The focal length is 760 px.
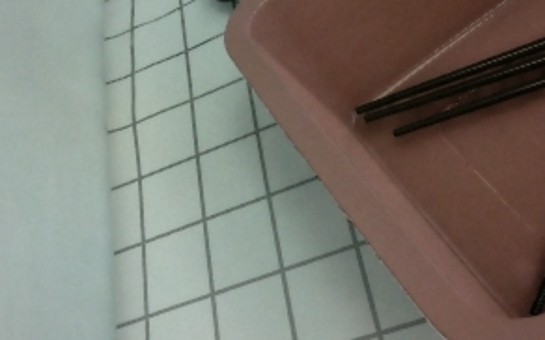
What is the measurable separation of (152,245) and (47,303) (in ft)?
0.292

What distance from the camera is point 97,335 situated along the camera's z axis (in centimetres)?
39.1

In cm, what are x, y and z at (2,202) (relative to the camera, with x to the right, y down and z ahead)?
(-12.7, 1.6, 35.1)

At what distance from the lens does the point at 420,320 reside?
350 millimetres

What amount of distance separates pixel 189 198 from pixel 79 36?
0.513ft

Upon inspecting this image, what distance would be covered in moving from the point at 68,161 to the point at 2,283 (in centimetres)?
11.5

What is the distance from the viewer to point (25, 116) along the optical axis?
0.401 meters

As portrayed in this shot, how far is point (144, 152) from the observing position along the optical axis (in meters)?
0.478

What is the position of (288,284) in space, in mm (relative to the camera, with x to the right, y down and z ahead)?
(8, 57, 386)

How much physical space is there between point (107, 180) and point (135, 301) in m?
0.090

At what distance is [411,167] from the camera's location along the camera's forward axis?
15.44 inches

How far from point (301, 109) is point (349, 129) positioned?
9.8 centimetres

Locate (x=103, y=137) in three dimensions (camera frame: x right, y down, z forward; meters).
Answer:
(-0.111, -0.021, 0.490)

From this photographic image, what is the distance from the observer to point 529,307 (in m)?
0.334

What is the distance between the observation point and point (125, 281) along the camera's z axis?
1.404 feet

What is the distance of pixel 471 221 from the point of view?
36.5 cm

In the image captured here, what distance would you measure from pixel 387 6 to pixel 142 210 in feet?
0.601

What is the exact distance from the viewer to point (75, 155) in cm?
44.2
